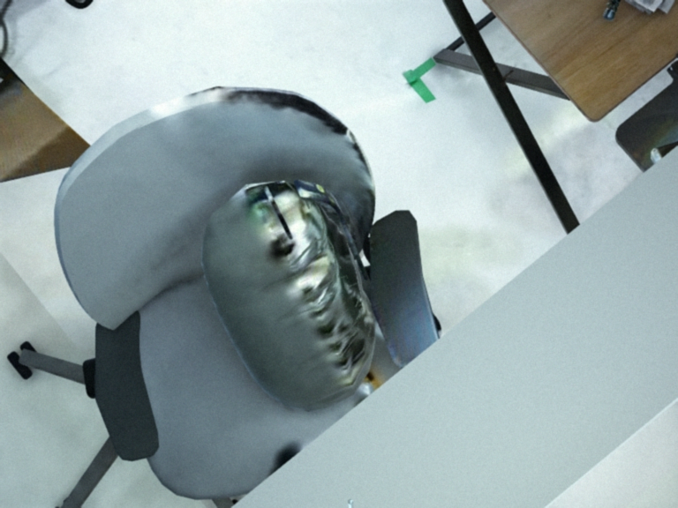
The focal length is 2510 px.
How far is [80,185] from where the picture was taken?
414.3 cm

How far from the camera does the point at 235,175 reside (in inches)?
171.39

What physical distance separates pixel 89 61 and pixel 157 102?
0.546 ft

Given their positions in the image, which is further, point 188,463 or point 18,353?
point 18,353

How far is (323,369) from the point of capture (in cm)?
432.6

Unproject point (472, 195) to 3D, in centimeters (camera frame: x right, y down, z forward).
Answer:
(26.9, -11.8, 505.5)

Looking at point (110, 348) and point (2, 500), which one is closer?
point (110, 348)

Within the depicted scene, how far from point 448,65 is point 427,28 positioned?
13.4 centimetres

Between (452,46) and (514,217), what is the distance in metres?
0.372

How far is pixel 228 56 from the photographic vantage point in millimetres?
5130

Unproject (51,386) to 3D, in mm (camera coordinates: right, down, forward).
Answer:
(-571, 264, 4994)

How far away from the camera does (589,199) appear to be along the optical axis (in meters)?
5.047

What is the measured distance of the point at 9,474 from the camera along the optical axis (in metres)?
4.959

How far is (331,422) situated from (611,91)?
776 mm

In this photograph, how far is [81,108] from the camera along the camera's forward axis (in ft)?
16.778

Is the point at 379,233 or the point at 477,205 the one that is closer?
the point at 379,233

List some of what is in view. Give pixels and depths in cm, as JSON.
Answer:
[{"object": "rucksack", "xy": [305, 267], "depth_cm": 419.8}]

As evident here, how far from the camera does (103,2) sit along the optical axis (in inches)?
203.19
